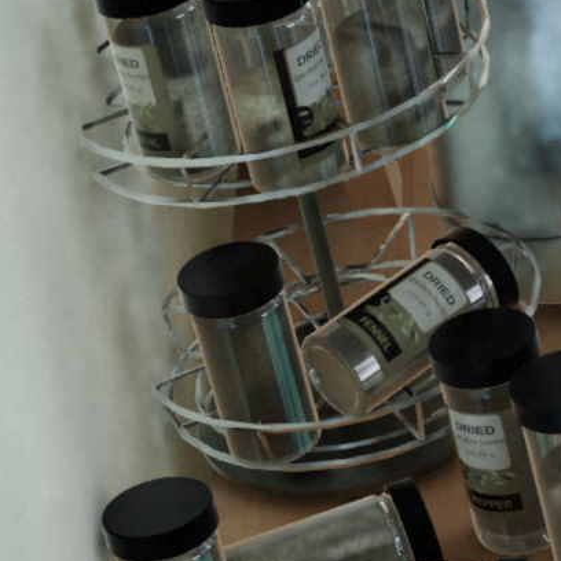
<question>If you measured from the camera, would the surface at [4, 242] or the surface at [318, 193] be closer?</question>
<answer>the surface at [4, 242]</answer>
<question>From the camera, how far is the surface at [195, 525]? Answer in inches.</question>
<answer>42.7in</answer>
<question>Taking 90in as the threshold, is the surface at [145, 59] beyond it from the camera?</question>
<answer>no</answer>
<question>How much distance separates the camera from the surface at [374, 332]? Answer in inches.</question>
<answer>47.1in</answer>
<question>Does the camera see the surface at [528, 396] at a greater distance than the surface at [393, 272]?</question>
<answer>no</answer>
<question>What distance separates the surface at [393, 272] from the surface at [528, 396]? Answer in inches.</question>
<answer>11.8in</answer>
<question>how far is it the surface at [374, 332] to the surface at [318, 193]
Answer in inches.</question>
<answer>11.8in</answer>
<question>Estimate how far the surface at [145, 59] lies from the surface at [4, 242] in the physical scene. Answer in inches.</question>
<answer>6.1in</answer>
